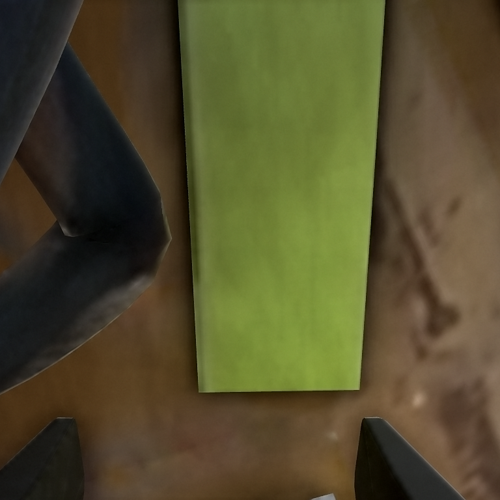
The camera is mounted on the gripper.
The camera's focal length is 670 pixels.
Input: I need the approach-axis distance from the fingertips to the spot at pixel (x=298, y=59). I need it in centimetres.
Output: 1.3 cm in the pointing direction.
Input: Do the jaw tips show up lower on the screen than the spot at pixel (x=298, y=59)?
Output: Yes.
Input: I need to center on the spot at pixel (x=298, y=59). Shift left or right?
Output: Should be right.
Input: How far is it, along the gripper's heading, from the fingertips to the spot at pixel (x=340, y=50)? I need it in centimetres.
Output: 1.3 cm forward.
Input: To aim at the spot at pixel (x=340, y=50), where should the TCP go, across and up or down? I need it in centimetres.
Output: The offset is 1.5 cm right and 5.6 cm up.
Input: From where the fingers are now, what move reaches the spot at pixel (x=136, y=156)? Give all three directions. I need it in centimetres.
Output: Looks like 1.0 cm left, 4.4 cm up and 0.8 cm forward.
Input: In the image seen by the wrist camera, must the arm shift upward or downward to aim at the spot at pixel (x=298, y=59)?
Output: It's up.
